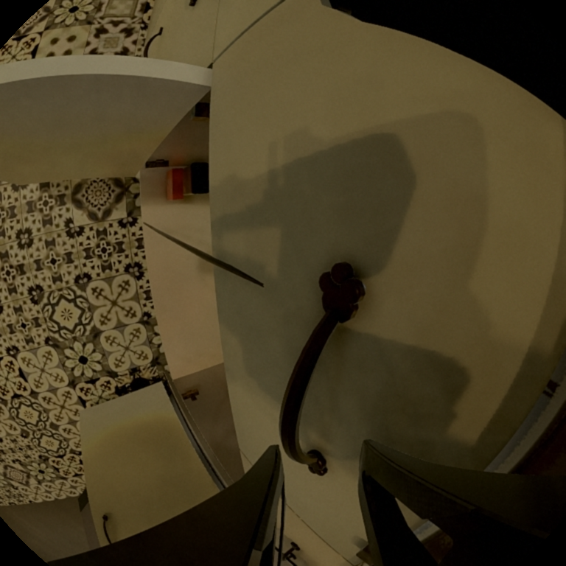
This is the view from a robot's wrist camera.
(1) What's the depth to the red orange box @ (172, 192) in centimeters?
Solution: The depth is 66.3cm.
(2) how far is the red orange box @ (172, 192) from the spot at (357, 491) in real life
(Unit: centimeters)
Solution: Around 76.9cm, point to point.
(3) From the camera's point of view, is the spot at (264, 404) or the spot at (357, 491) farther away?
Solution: The spot at (264, 404) sits farther back.
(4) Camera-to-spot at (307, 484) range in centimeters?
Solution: Maybe 14.7cm.
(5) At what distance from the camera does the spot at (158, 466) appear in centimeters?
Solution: Roughly 54.1cm.
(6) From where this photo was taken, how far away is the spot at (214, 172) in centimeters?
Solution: Approximately 15.8cm.
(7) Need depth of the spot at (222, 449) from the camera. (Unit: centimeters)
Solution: Estimated at 62.5cm.
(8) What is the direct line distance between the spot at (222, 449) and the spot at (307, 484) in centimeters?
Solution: 62.3cm
